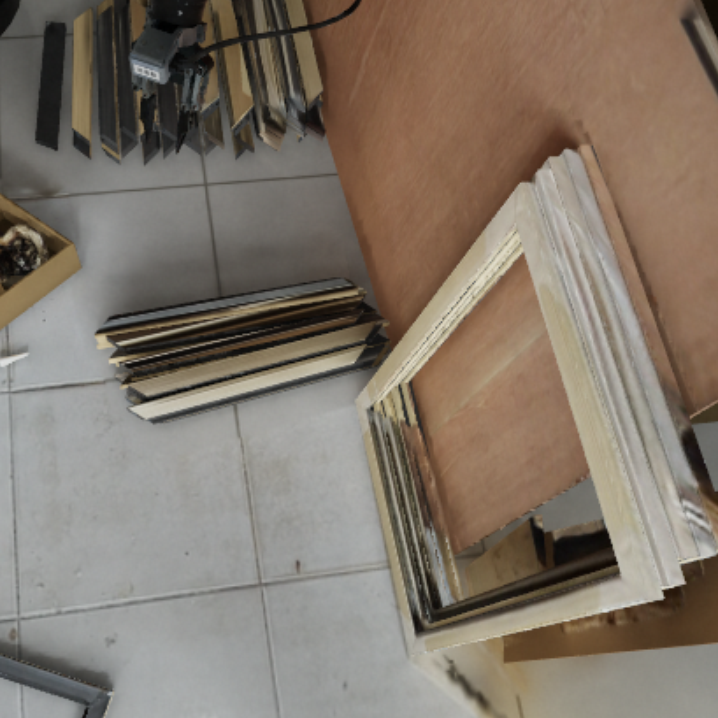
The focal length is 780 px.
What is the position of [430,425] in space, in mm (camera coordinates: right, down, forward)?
(92, 89, 1035)

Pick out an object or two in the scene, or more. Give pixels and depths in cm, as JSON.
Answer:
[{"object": "long frame moulding", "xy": [144, 320], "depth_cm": 102.1}]

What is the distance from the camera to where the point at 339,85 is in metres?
1.184

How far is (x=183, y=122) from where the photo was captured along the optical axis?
0.954 m

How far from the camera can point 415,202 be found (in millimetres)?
1005

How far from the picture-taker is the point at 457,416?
3.167 ft

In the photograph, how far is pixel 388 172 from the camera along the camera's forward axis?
3.493 feet

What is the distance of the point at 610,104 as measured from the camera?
0.672 metres

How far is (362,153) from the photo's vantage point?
1137mm

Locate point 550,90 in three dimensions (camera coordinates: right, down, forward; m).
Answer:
(0.165, -0.233, 0.739)

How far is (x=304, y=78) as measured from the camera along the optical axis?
1.190 meters

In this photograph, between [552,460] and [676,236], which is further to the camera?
[552,460]

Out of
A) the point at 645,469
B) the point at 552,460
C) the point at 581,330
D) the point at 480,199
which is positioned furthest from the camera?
the point at 480,199

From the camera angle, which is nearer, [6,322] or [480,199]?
[480,199]

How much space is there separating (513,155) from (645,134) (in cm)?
17.7

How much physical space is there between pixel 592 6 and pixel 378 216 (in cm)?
46.9

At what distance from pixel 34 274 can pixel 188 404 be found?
270 mm

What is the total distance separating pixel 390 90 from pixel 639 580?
2.292ft
